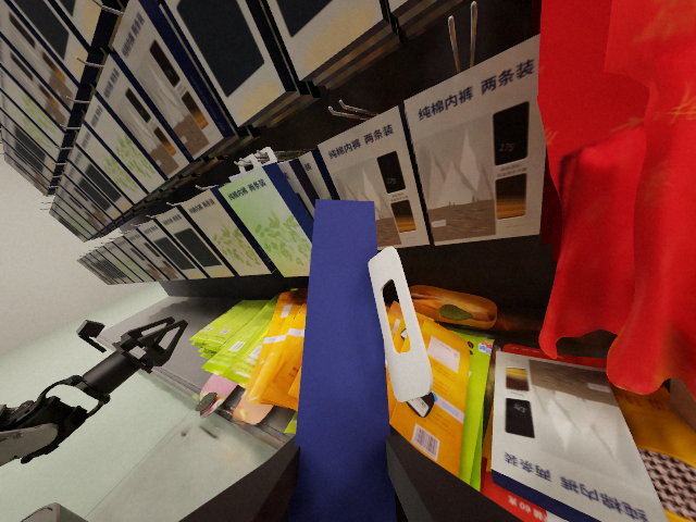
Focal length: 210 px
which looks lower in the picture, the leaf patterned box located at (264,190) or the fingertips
the fingertips
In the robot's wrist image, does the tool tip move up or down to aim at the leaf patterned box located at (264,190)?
up
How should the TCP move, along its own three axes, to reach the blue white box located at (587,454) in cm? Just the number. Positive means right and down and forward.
+27.8, +14.3, +15.7
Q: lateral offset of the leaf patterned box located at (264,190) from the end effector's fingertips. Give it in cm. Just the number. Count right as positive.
-12.9
